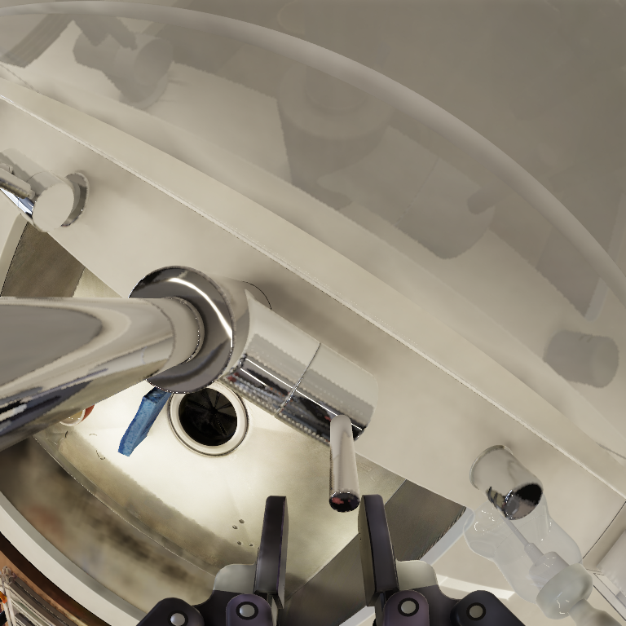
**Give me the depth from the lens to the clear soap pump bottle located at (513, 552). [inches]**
6.4 in

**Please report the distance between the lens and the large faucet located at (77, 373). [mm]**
46 mm

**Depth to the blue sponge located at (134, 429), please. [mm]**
345 mm

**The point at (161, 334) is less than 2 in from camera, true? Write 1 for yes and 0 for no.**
0

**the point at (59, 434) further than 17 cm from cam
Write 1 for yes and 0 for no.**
1

